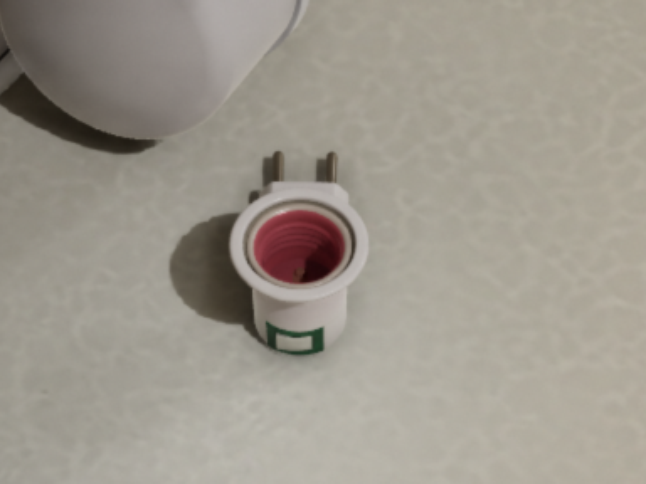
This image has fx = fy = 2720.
Q1. Q: distance between the point at (143, 22) and the white plug adapter at (293, 298)?
(a) 232 mm
(b) 494 mm
(c) 51 mm
(d) 109 mm
A1. (d) 109 mm

Q2. The white plug adapter at (293, 298) closer than 400 mm to the lens?
(a) Yes
(b) No
A2. (b) No

Q3. What depth would a depth sensor at the camera report for the point at (29, 31)?
(a) 1491 mm
(b) 610 mm
(c) 953 mm
A3. (c) 953 mm

Q4. From this vantage point, how far off is the point at (174, 417)?
(a) 502 mm
(b) 3230 mm
(c) 933 mm
(d) 1736 mm
A4. (c) 933 mm

Q5. Measure the straight-line distance from the point at (128, 47) to the point at (174, 417).
(a) 128 mm
(b) 62 mm
(c) 266 mm
A5. (a) 128 mm

